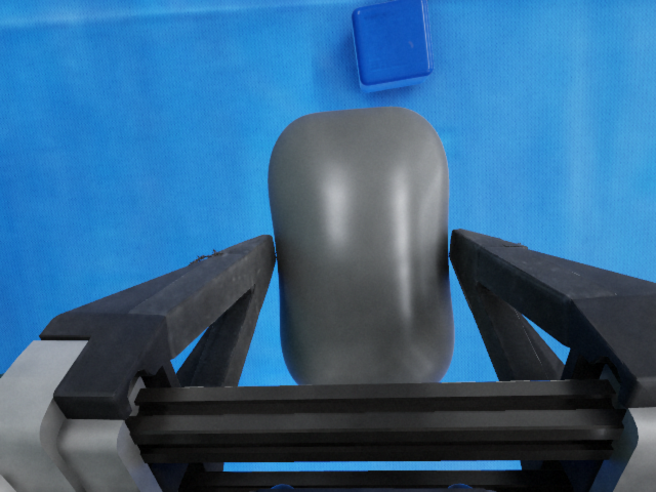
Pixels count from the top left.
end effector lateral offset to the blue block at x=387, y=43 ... Right: 16 mm
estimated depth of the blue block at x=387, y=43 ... 252 mm
